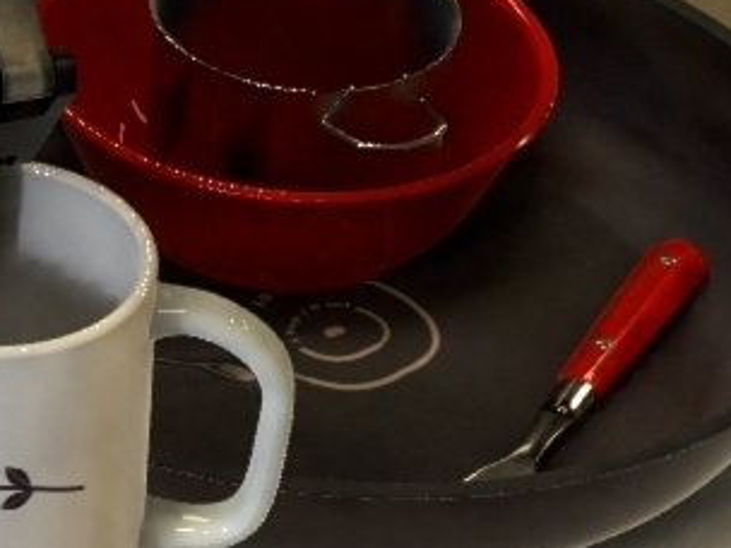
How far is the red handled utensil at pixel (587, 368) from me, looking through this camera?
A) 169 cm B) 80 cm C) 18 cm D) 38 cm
A)

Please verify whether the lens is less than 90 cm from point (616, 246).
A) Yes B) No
B)

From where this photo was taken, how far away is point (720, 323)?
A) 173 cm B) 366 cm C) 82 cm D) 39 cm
A)

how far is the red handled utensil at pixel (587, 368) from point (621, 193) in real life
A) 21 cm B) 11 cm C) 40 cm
B)

